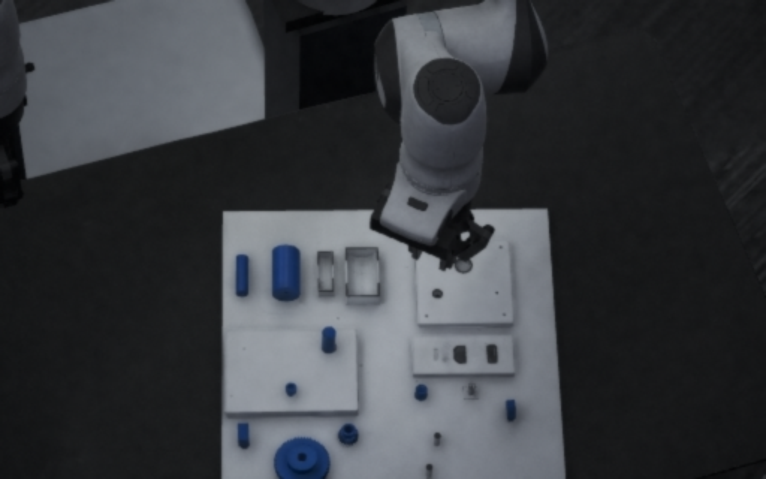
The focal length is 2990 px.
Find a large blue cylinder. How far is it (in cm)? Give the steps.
Position in the image: (282, 280)
Opposite edges: (286, 244), (286, 300)
Size in pixels = 300 - 244 = 56 px
Physical size ≈ 6.6 cm
Depth = focal length × physical size / size in pixels = 2990 × 6.6 / 56 = 352.4 cm
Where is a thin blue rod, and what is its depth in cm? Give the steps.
Position in the image: (240, 282)
Opposite edges: (242, 254), (242, 296)
Size in pixels = 296 - 254 = 42 px
Physical size ≈ 5.1 cm
Depth = focal length × physical size / size in pixels = 2990 × 5.1 / 42 = 363.1 cm
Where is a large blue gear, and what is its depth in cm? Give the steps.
Position in the image: (307, 461)
Opposite edges: (274, 458), (328, 458)
Size in pixels = 328 - 274 = 54 px
Physical size ≈ 6.1 cm
Depth = focal length × physical size / size in pixels = 2990 × 6.1 / 54 = 337.8 cm
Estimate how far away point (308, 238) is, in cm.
351.4
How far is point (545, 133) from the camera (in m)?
3.61
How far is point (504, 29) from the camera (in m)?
3.12
